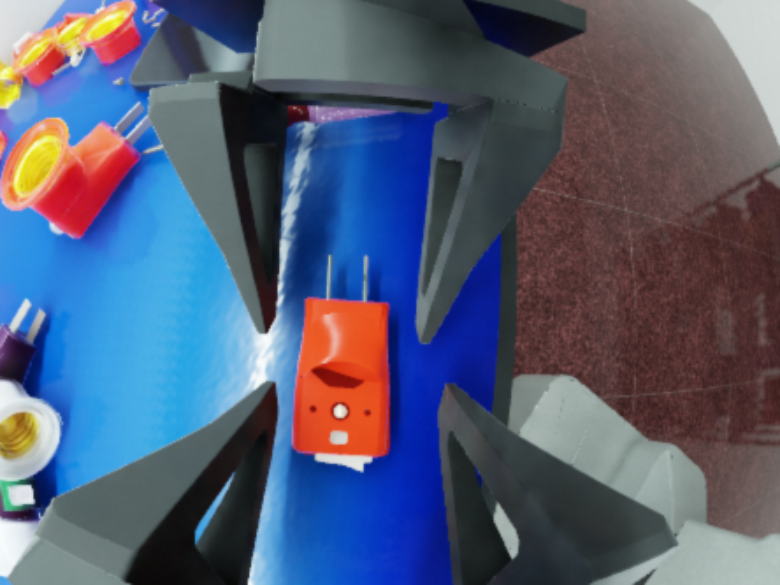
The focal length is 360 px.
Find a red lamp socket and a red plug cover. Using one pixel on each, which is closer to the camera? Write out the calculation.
Red lamp socket: pixel (115, 20), depth ≈ 16.2 cm
Red plug cover: pixel (346, 353), depth ≈ 10.8 cm
Compare the depths: 10.8 < 16.2
Answer: red plug cover
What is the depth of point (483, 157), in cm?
7.5
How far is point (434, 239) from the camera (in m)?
0.122
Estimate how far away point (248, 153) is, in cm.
11.8
